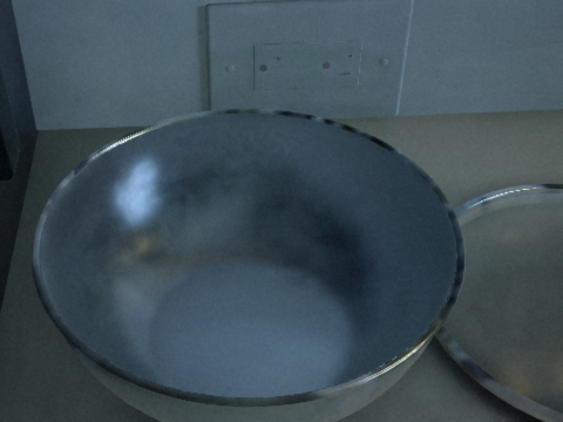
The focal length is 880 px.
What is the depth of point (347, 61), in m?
0.545
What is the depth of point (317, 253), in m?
0.477
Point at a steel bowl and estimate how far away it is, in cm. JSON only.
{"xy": [183, 272], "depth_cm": 47.9}
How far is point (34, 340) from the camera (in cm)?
45.0
